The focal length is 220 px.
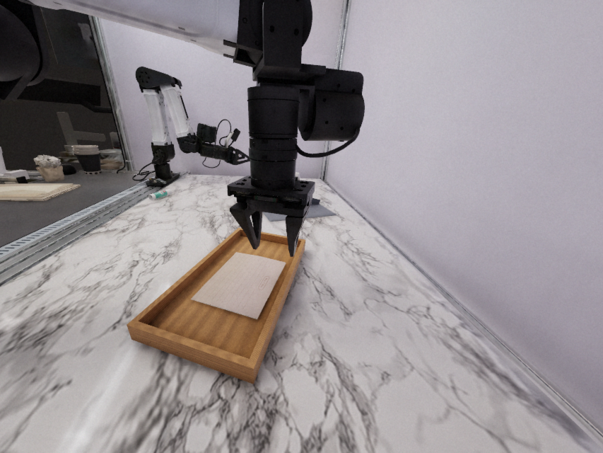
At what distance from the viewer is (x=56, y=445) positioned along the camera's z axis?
0.152m

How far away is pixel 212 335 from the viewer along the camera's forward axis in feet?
0.827

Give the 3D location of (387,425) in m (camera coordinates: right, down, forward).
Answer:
(0.076, 0.183, 0.210)

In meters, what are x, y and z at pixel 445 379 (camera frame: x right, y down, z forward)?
(0.155, 0.170, 0.259)

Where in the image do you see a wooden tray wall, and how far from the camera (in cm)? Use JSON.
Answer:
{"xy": [179, 287], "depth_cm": 30.0}

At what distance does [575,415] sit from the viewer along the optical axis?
0.869ft

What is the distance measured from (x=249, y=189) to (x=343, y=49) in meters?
1.079

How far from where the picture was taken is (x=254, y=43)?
0.608 feet

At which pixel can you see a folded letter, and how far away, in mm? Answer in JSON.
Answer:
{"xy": [248, 296], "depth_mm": 313}

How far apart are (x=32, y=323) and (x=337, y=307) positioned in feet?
1.333

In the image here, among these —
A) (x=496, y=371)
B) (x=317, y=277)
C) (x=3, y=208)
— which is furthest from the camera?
(x=3, y=208)

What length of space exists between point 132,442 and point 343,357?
21.4cm

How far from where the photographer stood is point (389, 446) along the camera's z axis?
0.196 metres

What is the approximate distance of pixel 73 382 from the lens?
19.1 cm

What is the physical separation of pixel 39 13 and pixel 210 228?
0.406 metres

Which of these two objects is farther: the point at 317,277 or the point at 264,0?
the point at 317,277

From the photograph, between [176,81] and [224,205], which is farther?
[176,81]

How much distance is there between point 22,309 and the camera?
25.0cm

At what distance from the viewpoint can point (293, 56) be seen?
195 millimetres
